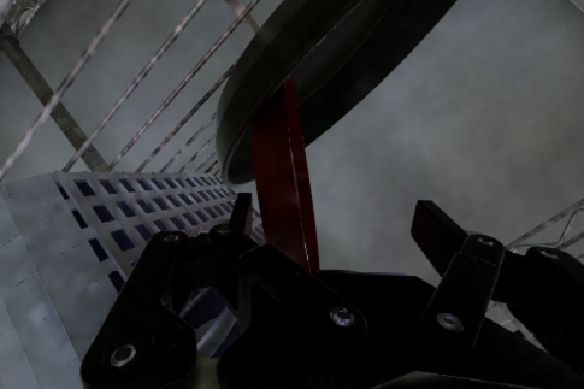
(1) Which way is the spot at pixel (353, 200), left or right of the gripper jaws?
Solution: right
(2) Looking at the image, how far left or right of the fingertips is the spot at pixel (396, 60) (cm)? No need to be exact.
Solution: right 10
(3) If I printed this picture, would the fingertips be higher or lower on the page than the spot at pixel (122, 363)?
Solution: higher
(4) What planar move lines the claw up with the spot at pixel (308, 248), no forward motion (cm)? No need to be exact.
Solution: left 0; down 8
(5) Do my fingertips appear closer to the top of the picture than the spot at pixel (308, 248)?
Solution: yes
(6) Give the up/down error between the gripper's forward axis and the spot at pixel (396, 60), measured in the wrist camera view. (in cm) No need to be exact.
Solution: up 8
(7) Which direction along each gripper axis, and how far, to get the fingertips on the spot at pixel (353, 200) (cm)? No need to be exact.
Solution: right 11; down 16; forward 35
